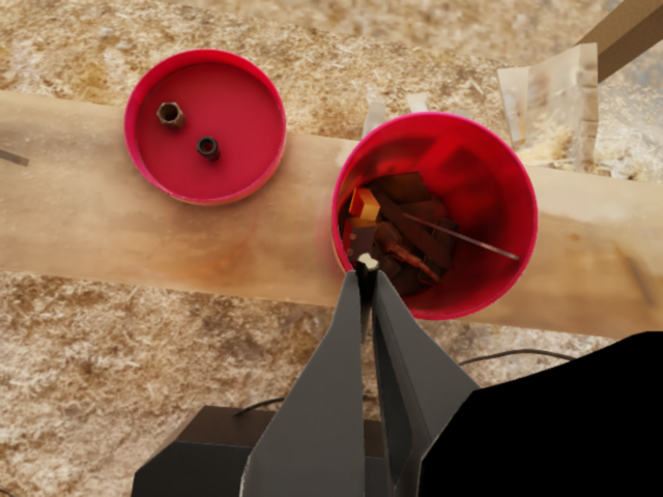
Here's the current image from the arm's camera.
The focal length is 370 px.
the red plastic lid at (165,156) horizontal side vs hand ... left
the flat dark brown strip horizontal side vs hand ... right
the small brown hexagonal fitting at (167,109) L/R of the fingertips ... left
